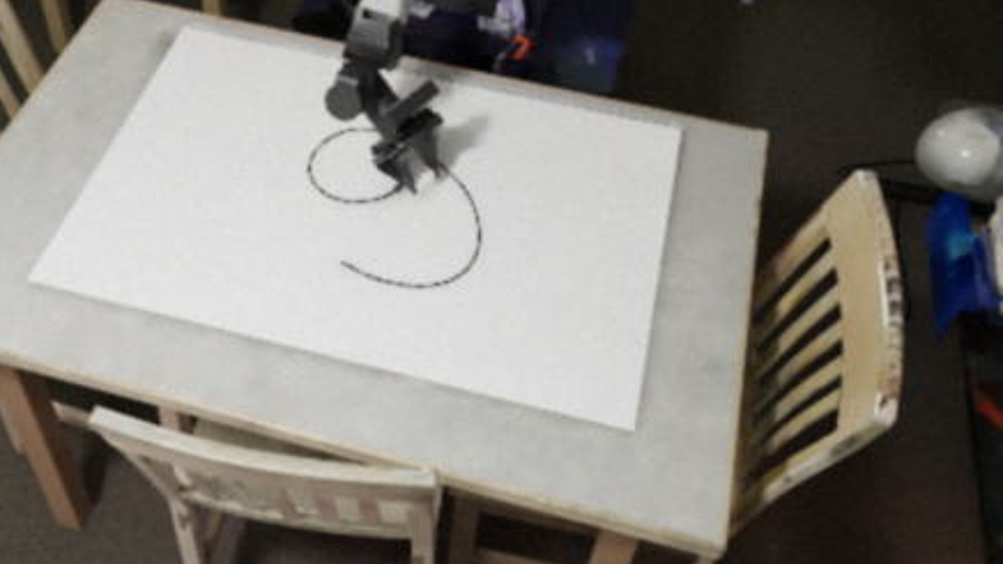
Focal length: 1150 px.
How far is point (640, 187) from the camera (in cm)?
182.5
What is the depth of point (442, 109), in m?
1.93
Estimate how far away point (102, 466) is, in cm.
230.5
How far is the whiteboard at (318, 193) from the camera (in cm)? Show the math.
Actual span ≈ 88.7 cm
Opposite edges: (113, 142), (657, 277)
Apparent span = √((657 − 113)² + (277 − 142)²) = 561 px
Depth = focal length × actual span ÷ apparent span = 1150 × 88.7 ÷ 561 = 181.8 cm
